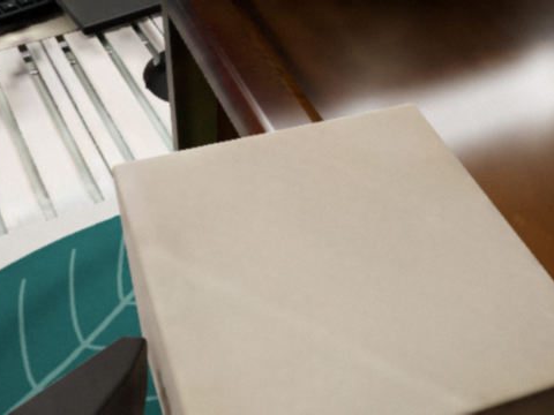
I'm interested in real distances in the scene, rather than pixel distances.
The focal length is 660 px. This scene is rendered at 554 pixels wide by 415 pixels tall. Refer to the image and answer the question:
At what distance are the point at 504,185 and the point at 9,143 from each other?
0.495m

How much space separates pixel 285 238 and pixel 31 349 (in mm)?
402

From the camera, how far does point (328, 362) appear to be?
0.075 metres

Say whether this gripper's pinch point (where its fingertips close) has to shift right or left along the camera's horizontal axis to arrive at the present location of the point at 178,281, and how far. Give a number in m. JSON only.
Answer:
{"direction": "left", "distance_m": 0.018}

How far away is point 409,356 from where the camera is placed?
0.076m

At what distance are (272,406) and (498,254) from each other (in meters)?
0.036

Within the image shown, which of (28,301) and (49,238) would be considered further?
(49,238)

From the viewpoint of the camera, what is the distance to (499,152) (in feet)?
0.645

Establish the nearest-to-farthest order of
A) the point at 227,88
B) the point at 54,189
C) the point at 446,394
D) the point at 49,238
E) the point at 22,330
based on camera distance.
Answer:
1. the point at 446,394
2. the point at 227,88
3. the point at 22,330
4. the point at 49,238
5. the point at 54,189

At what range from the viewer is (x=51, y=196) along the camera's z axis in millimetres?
538

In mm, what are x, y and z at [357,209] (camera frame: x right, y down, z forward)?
(11, 0, 90)

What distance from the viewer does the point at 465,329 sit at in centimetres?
7.9

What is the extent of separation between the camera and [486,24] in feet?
0.796

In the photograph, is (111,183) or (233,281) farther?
(111,183)

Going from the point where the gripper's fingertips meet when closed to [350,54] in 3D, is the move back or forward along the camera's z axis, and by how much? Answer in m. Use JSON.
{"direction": "forward", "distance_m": 0.117}

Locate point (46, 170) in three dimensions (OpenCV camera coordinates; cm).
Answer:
(-19.8, -3.2, 55.8)

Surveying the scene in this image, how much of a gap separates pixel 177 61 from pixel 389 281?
9.01 inches

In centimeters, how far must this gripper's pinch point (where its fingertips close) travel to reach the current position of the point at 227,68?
12.9

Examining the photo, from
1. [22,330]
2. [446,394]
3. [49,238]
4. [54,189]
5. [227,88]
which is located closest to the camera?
[446,394]

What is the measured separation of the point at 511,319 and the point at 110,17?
685 millimetres

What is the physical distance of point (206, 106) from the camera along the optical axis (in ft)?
1.038

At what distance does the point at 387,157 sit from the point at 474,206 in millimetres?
14

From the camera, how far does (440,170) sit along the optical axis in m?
0.096

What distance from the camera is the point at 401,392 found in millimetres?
73

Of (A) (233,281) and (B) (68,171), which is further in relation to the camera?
(B) (68,171)

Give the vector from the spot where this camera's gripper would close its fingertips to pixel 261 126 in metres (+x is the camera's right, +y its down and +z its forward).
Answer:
(-0.010, -0.052, 0.087)

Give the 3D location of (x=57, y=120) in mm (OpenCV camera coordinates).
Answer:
(-209, -83, 619)
